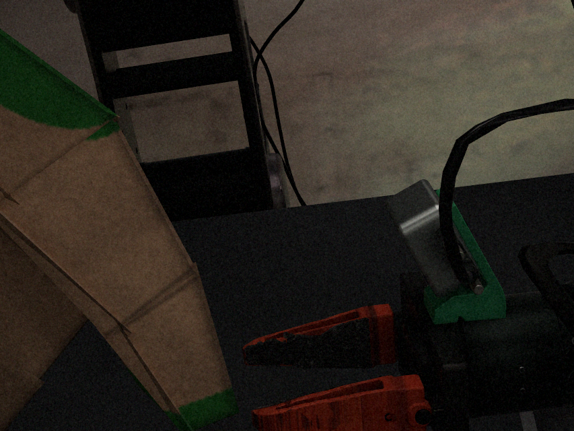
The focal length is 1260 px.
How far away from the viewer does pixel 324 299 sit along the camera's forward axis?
94.4 centimetres

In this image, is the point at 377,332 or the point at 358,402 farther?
the point at 377,332

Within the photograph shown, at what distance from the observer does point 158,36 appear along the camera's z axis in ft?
4.25

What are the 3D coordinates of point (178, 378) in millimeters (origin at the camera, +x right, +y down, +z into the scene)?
(-51, 76, 586)

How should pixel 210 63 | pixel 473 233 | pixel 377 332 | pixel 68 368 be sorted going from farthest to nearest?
pixel 210 63 > pixel 473 233 > pixel 68 368 > pixel 377 332

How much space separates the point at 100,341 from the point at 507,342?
439 millimetres

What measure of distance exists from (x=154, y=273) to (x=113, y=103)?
77.6 cm

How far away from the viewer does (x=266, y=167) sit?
1353 millimetres

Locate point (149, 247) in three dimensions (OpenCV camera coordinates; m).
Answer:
(-0.062, 0.014, 0.565)

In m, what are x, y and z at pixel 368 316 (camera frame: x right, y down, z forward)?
(0.041, 0.050, 0.625)

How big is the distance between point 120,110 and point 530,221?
0.54 meters

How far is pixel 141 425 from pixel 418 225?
36.1 cm

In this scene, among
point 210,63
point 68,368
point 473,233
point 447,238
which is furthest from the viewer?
point 210,63

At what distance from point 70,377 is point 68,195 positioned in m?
0.38

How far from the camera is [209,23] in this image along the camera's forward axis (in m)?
1.29

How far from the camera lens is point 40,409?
88.3 cm

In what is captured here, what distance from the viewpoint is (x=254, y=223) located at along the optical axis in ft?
3.46

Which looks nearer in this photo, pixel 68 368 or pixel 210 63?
pixel 68 368

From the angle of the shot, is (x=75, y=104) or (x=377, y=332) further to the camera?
(x=377, y=332)

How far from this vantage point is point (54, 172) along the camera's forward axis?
55.4cm

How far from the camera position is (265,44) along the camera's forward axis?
4.420 ft

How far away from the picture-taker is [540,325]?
580 mm
